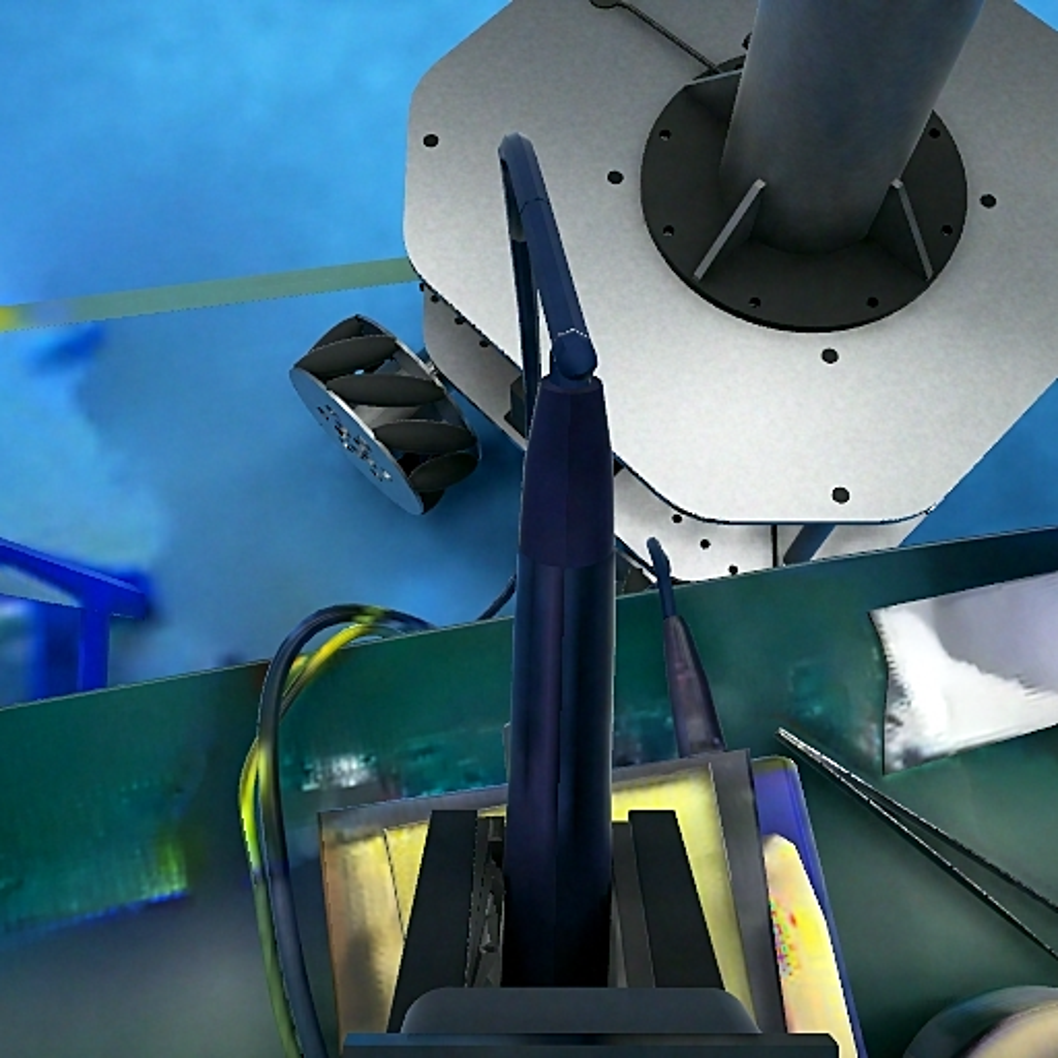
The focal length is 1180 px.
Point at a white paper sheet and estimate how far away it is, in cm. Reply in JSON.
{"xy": [963, 703], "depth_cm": 36.5}
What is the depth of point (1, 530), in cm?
117.0
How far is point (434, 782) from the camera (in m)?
0.361
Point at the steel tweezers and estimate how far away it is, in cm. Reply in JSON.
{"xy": [831, 769], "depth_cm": 35.8}
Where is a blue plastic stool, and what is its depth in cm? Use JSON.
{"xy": [60, 579], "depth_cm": 98.3}
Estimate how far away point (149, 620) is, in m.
1.139
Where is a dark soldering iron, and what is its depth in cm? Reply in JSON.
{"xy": [558, 716], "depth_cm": 13.4}
